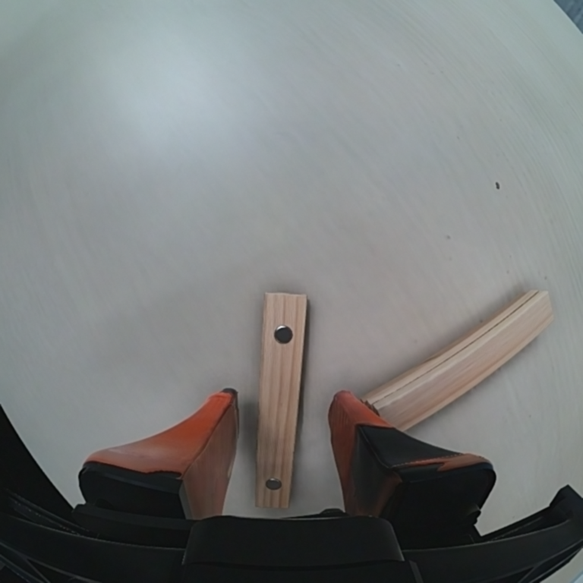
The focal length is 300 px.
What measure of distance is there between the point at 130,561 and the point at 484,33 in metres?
0.30

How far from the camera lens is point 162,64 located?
11.7 centimetres

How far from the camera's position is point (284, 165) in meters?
0.12

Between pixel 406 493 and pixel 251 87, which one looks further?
pixel 251 87

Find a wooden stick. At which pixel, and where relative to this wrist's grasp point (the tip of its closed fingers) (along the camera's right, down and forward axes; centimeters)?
(278,465), offset (-0.4, 3.2, 0.6)

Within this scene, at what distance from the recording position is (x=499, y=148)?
126 mm

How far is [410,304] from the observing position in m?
0.13

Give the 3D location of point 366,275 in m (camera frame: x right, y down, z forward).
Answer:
(0.032, -0.007, 0.125)

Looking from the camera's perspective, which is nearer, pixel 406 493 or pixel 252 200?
pixel 406 493

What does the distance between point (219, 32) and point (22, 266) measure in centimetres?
17.2

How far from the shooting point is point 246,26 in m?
0.12

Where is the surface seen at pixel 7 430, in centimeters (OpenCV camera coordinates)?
(-54.5, 26.8, 33.3)

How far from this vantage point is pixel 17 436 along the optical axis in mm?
335

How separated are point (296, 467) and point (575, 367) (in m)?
0.20

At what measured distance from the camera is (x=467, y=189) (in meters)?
0.13

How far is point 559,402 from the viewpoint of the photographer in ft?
0.44

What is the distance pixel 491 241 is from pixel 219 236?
0.13 m
